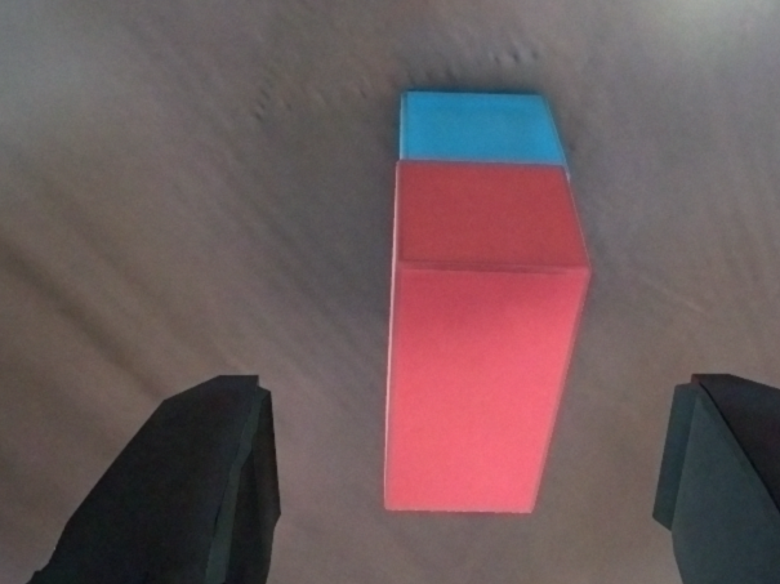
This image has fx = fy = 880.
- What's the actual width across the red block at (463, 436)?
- 1.1 inches
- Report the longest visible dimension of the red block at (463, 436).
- 2.5 inches
